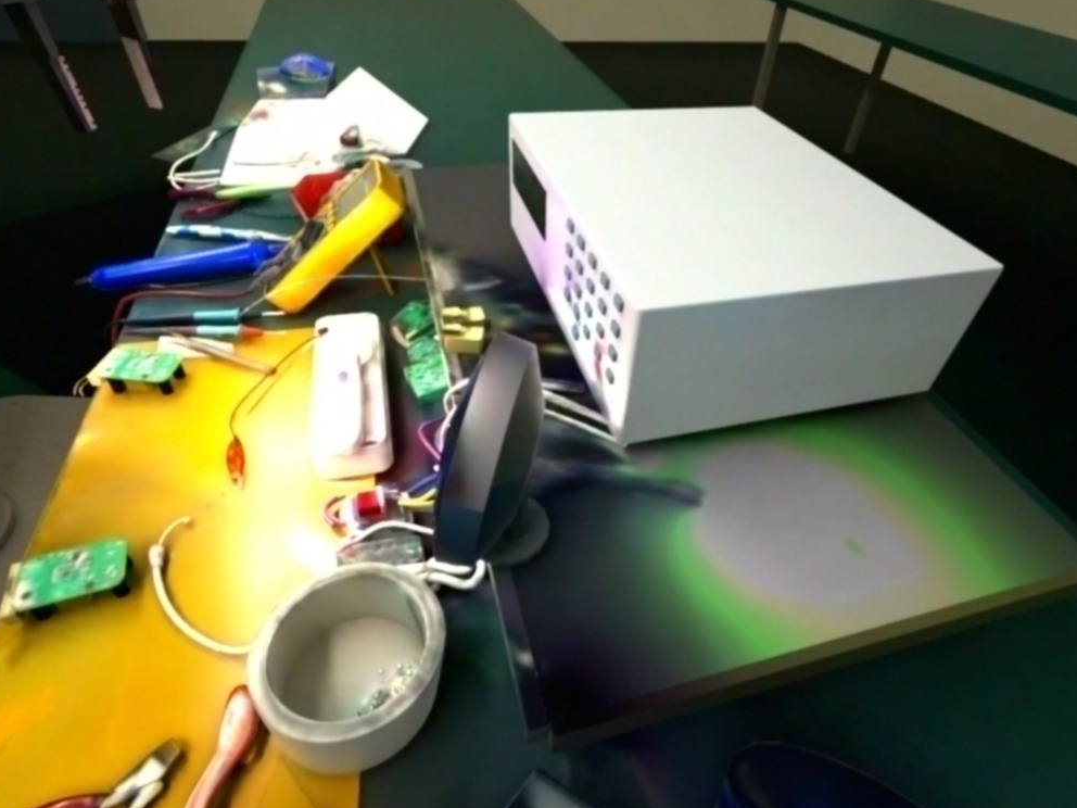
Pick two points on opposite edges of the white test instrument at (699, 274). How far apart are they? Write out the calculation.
Actual size ≈ 32.1 cm
Edges: (537, 279), (1002, 266)
Size in pixels = √((1002 - 537)² + (279 - 266)²) = 465 px
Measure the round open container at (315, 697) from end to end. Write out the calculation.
Actual size ≈ 10.8 cm
Edges: (297, 586), (408, 741)
Size in pixels = √((408 - 297)² + (741 - 586)²) = 191 px
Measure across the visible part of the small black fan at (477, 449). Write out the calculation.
Actual size ≈ 4.4 cm
Edges: (442, 449), (536, 449)
Size in pixels = 536 - 442 = 94 px
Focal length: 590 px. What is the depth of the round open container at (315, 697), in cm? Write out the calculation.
Depth = focal length × actual size / size in pixels = 590 × 10.8 / 191 = 33.4 cm
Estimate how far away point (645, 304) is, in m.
0.316
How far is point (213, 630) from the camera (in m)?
0.388
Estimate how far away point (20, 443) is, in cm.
92.4
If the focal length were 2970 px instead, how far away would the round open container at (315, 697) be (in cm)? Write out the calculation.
Depth = focal length × actual size / size in pixels = 2970 × 10.8 / 191 = 167.9 cm
